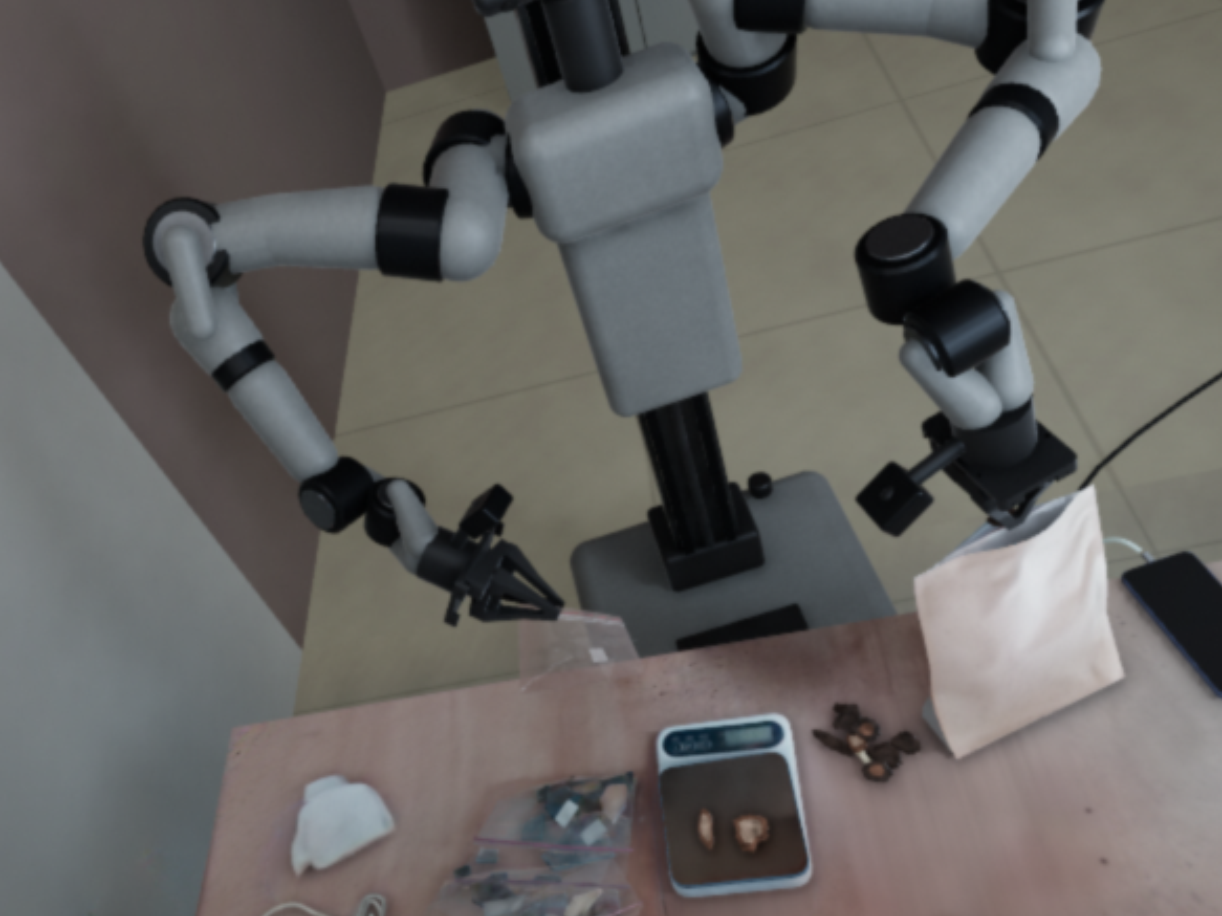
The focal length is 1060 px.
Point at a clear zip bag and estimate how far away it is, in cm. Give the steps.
Position in the image: (602, 648)
Opposite edges: (520, 654), (628, 635)
Size in pixels = √((628 - 520)² + (654 - 635)²) = 110 px
Physical size ≈ 11.7 cm
Distance = focal length · physical size / size in pixels = 1060 · 11.7 / 110 = 112.7 cm
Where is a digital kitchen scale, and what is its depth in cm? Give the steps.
Position in the image: (761, 759)
Opposite edges: (721, 719), (743, 892)
Size in pixels = √((743 - 721)² + (892 - 719)²) = 174 px
Physical size ≈ 17.9 cm
Distance = focal length · physical size / size in pixels = 1060 · 17.9 / 174 = 109.0 cm
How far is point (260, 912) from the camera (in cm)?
112.8
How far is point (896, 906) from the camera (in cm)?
93.7
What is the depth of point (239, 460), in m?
2.08
